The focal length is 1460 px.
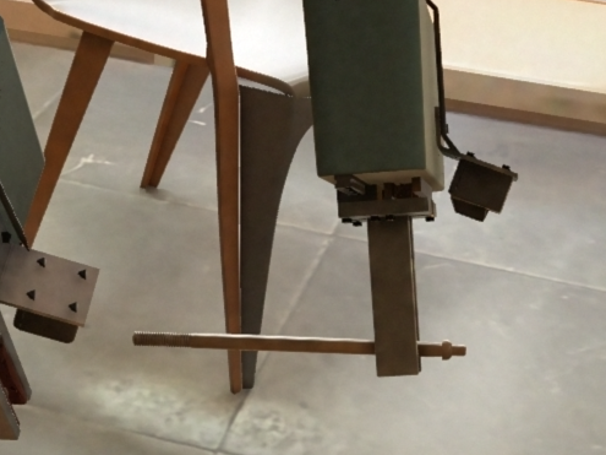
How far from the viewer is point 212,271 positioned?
6.903ft

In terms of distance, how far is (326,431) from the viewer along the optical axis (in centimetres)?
179.5

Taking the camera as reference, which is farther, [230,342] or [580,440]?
[580,440]

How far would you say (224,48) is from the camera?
1.65 metres

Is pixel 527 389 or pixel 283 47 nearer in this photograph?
pixel 283 47

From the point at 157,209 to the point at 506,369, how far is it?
24.44 inches

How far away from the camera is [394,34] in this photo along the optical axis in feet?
1.83

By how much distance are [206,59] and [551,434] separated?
2.091 feet

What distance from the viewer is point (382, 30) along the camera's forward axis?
1.832 ft

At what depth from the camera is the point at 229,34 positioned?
165.1 cm

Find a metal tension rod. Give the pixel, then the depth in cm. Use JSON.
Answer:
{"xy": [307, 345], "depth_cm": 63.3}

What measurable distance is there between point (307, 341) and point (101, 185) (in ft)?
5.59

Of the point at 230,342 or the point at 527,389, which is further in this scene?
the point at 527,389

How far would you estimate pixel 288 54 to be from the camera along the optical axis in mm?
1767

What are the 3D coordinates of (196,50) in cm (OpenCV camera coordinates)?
(-12.6, -20.8, 173.3)

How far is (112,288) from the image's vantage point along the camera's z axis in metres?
2.04

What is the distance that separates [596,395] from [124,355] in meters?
0.62

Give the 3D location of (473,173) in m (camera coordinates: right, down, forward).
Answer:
(0.072, -0.023, 0.619)
